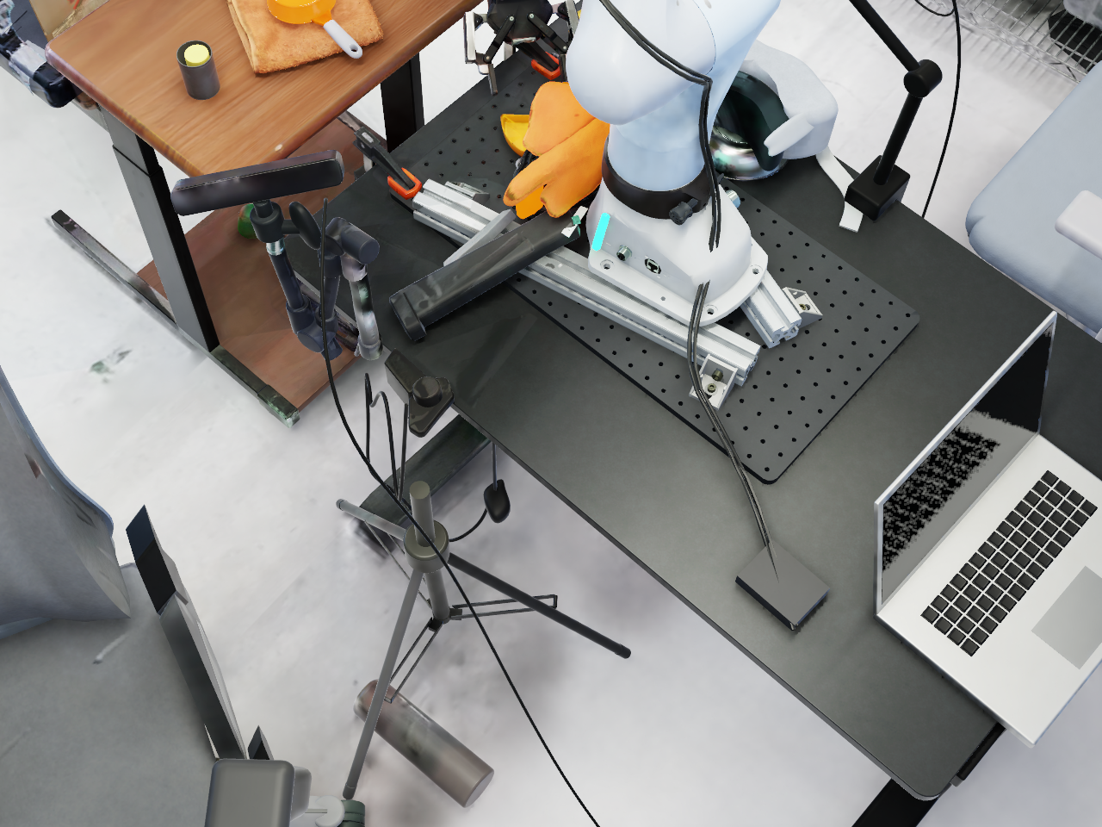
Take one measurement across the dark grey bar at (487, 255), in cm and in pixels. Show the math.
Real size ≈ 6.7 cm
Edges: (474, 235), (503, 280)
Apparent size = sqrt((503 - 474)^2 + (280 - 235)^2) = 54 px
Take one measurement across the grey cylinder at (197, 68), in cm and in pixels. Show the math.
Real size ≈ 7.4 cm
Edges: (190, 40), (205, 99)
Apparent size = sqrt((205 - 190)^2 + (99 - 40)^2) = 61 px
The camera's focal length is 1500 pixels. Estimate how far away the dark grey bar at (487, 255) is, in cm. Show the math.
Depth = focal length * real size / apparent size = 1500 * 6.7 / 54 = 186.1 cm
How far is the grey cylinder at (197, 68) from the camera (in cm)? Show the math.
Depth = focal length * real size / apparent size = 1500 * 7.4 / 61 = 182.0 cm
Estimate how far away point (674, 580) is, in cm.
164.6
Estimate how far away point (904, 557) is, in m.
1.59
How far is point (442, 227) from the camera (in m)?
1.83
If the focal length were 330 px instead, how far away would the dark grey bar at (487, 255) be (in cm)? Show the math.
Depth = focal length * real size / apparent size = 330 * 6.7 / 54 = 40.9 cm
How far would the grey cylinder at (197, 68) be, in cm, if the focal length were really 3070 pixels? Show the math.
Depth = focal length * real size / apparent size = 3070 * 7.4 / 61 = 372.4 cm
